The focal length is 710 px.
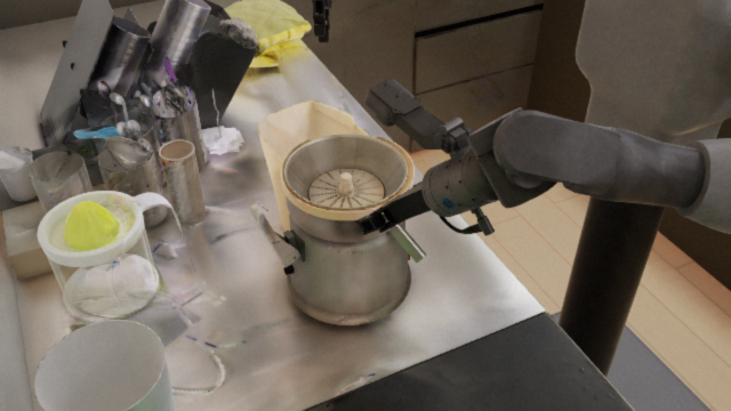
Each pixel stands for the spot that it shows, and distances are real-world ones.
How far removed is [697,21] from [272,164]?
26.18 inches

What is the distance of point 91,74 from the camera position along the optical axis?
53.72 inches

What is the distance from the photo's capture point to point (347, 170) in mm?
1111

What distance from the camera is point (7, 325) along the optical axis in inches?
39.87

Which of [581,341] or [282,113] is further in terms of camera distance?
[581,341]

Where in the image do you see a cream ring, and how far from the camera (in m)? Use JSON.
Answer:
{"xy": [303, 203], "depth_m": 0.985}

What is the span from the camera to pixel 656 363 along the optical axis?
1.761 metres

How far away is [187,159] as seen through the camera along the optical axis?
123.5 cm

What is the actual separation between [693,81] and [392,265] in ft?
1.635

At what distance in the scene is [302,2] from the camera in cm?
227.7

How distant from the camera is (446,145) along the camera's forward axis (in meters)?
0.702

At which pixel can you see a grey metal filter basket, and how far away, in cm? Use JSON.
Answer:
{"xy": [332, 159], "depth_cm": 111.4}

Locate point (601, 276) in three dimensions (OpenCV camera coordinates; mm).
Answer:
(446, 135, 1340)

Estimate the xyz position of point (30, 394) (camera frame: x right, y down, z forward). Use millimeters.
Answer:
(-483, 273, 1022)

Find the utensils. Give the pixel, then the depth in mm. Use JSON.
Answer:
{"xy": [178, 87], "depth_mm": 1398}

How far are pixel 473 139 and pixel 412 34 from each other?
6.493ft

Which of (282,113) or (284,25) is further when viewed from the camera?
(284,25)

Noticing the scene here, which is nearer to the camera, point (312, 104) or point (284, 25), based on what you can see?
point (312, 104)

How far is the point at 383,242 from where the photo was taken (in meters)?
1.044

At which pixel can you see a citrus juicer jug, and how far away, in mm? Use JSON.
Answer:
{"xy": [110, 289], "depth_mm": 1094}

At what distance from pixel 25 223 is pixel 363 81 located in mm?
1542
